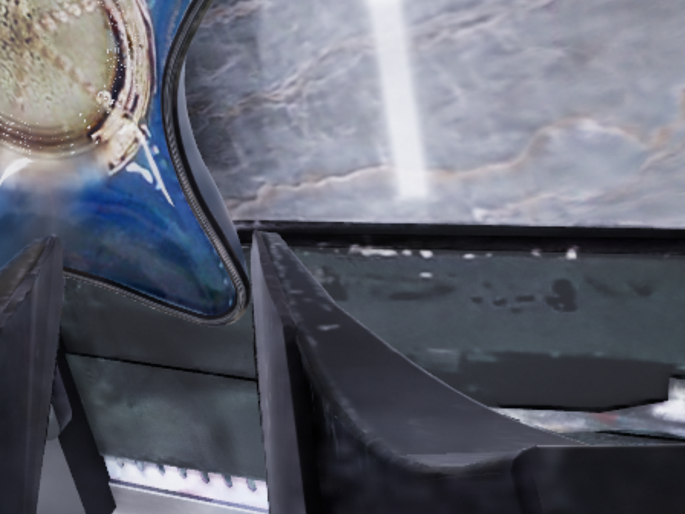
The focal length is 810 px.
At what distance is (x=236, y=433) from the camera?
1.090ft

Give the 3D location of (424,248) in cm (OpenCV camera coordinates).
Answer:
(2.4, -0.4, 26.6)

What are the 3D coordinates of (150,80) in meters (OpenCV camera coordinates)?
(-0.061, -0.056, 0.245)

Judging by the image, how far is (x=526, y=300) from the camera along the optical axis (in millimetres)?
265

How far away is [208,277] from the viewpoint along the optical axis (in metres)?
0.255

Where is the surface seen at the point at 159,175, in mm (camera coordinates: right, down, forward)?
(-61, -27, 259)

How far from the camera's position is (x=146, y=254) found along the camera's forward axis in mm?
262

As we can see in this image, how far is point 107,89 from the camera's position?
25.5 cm

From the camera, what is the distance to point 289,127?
25.6 centimetres

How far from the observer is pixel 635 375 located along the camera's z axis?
269 millimetres

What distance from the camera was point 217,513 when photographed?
0.361 meters

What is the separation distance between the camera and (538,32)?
0.222 meters
